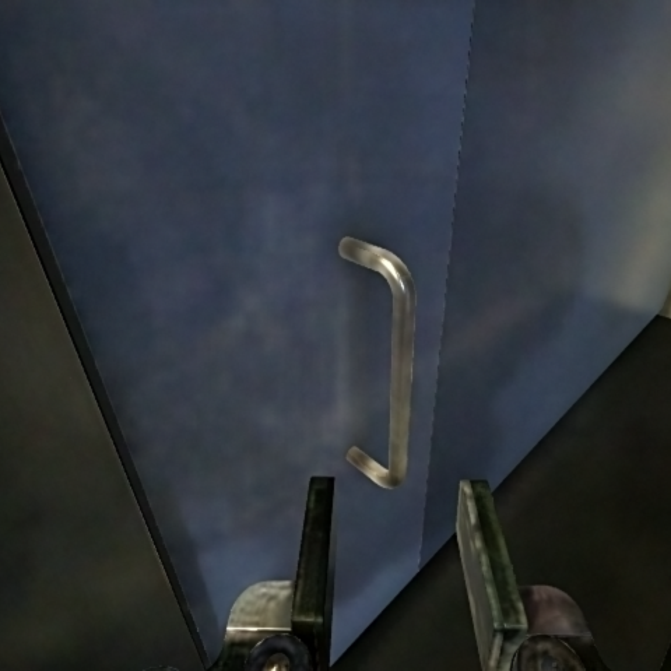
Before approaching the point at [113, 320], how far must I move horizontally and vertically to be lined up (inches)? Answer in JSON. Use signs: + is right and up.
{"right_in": -2.8, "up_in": 1.9}

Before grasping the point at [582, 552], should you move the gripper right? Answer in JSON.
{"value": true}

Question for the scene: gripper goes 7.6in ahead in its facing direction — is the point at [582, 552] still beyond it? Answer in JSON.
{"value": false}

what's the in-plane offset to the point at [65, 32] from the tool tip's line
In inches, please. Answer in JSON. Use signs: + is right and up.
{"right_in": -2.6, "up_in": 4.2}

